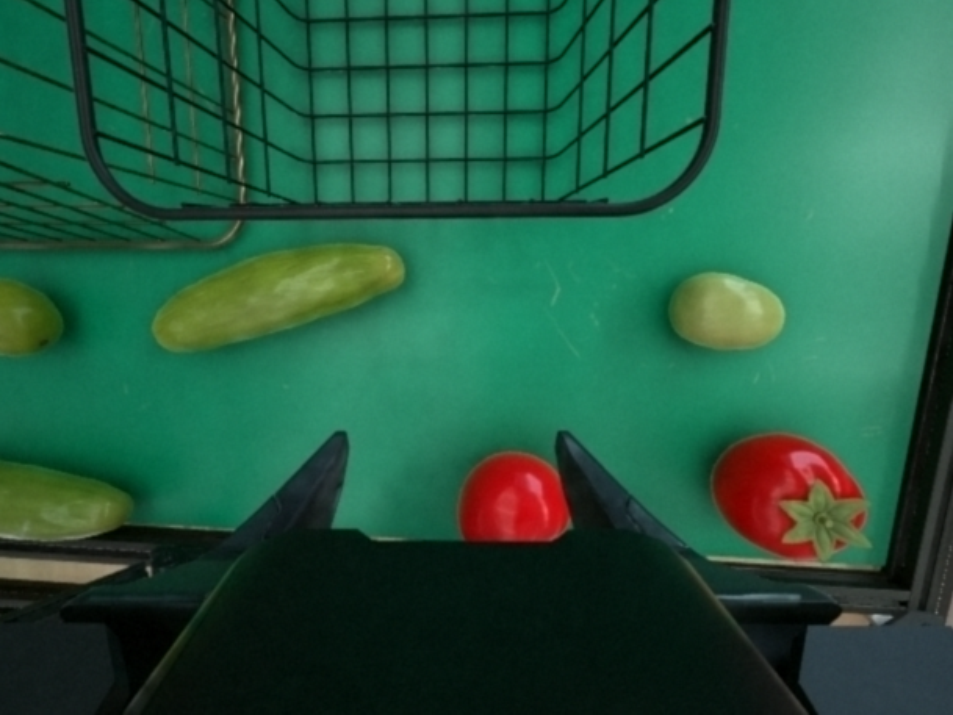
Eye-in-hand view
- How far forward until the jaws are level with the black wire basket at x=294, y=213? Tell me briefly.
- Approx. 3.3 cm.
- In the wrist camera, up or down from the end effector centerline, how far is the yellow-green cucumber at x=288, y=299? Answer in a sentence.
- You need 1.7 cm up.
- By how much, and which way, is the copper-coloured wire basket at x=190, y=244 off to the side of the gripper? Tell me briefly.
- Looks like 18.0 cm to the left.
- Would the jaws have to travel up or down in the wrist-cam image to be aimed directly at the surface at x=853, y=584? Tell me briefly.
- Down, in the image.
- How far back from the lens is the copper-coloured wire basket at x=190, y=244? Tell me briefly.
- Depth: 25.7 cm.
- Along the line the hand is pointing, how far ahead of the fingertips does the surface at x=427, y=46 lie? Tell me briefly.
- Roughly 19.3 cm ahead of the tips.
